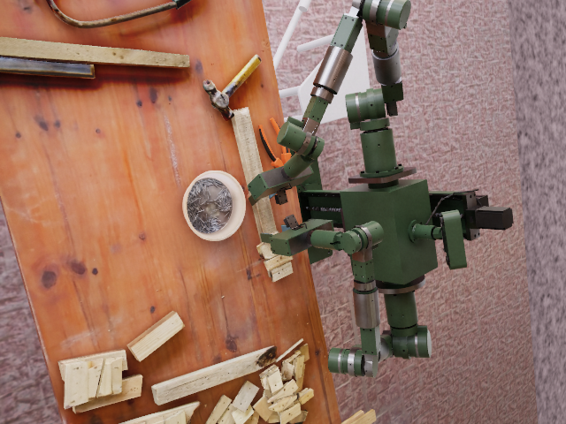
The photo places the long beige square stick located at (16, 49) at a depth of 104 centimetres.
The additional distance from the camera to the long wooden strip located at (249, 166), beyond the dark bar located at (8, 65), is 36 centimetres.
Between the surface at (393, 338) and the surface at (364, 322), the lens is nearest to the surface at (364, 322).
